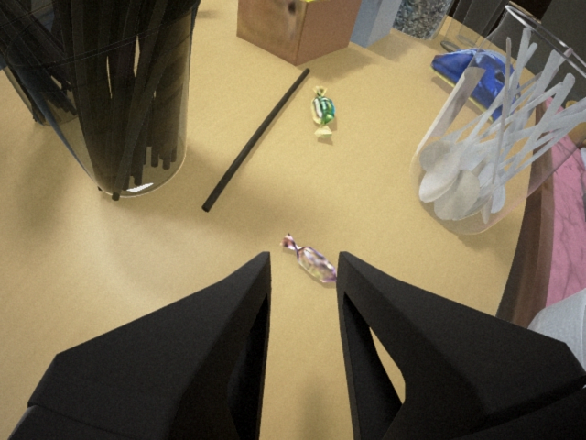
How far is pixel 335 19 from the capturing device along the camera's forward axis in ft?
0.94

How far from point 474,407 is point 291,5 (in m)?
0.32

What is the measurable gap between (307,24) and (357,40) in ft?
0.43

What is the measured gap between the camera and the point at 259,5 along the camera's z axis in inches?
10.63

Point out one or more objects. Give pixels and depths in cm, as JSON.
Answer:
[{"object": "black straw", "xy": [246, 151], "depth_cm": 21.7}, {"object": "clear cup", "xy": [100, 110], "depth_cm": 11.1}, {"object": "green wrapped candy", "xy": [319, 107], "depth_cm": 24.9}]

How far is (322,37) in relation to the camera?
29.4cm

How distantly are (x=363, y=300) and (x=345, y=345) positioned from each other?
0.082ft

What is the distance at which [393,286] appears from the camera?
57mm

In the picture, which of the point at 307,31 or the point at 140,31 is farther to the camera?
the point at 307,31

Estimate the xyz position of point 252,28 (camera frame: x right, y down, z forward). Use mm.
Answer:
(-47, -222, 300)

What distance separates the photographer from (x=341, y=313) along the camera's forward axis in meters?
0.09

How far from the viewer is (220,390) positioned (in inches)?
1.44

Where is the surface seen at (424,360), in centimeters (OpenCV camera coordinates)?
(1.8, 1.9, 3.5)

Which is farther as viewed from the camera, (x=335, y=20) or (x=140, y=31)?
(x=335, y=20)

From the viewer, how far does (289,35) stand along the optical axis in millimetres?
275

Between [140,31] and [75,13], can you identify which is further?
[140,31]

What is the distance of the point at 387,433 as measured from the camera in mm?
44
